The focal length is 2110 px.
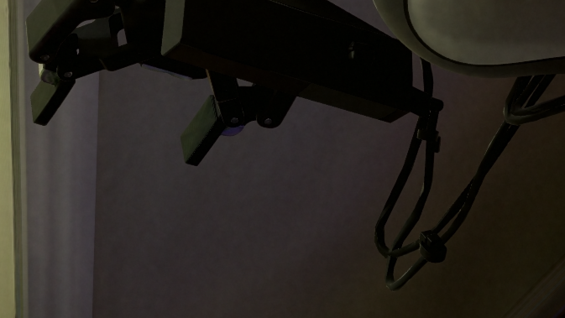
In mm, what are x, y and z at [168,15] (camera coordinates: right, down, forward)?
(-54, -68, 1002)

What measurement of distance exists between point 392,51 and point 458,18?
125mm

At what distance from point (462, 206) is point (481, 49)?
14.5cm

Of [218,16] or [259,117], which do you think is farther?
[259,117]

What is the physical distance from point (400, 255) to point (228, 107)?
13.9cm

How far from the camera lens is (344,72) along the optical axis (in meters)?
1.03

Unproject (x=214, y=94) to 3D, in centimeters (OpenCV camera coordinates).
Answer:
(-3.7, -3.5, 113.5)

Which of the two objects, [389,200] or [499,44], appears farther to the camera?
[389,200]

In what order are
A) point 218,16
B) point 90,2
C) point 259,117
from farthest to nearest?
point 259,117
point 90,2
point 218,16

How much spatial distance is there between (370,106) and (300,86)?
0.132 ft

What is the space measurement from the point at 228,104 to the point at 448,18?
0.25 m

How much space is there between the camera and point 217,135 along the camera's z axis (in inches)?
46.02

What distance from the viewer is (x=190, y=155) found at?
3.867 ft

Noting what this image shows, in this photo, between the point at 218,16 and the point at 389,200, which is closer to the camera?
the point at 218,16

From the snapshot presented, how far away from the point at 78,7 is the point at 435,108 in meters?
0.19

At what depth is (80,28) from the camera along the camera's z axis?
1122 millimetres

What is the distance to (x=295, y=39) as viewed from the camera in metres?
1.02

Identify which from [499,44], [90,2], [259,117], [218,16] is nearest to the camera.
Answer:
[499,44]

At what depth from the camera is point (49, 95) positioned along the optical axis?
1.13 m

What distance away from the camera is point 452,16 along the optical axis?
0.92 m

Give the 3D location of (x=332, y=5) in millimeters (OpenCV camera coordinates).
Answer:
(25, -76, 1046)

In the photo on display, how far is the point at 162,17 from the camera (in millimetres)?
1096

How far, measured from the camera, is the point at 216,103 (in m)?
1.17
